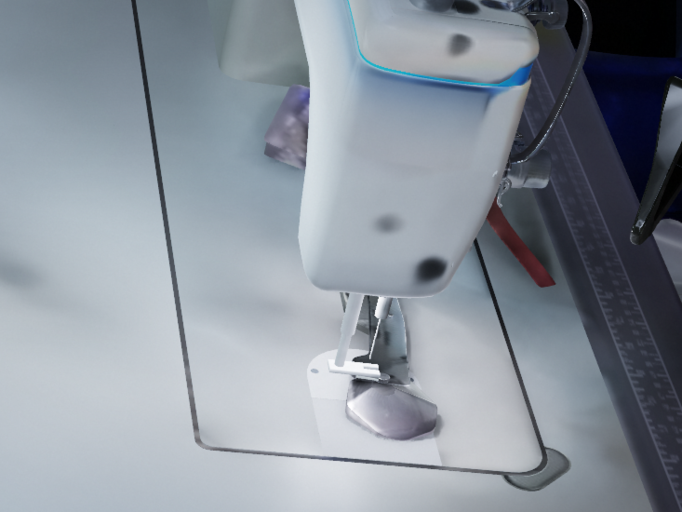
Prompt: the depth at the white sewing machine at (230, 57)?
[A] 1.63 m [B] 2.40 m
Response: A

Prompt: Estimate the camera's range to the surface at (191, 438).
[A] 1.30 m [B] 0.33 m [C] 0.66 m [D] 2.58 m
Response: A

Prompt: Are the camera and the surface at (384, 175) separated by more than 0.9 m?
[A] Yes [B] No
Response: A

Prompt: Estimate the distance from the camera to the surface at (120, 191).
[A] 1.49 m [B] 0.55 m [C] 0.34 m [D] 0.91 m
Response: A

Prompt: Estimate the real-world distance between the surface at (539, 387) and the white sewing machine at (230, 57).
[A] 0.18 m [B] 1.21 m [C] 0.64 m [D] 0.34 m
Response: D

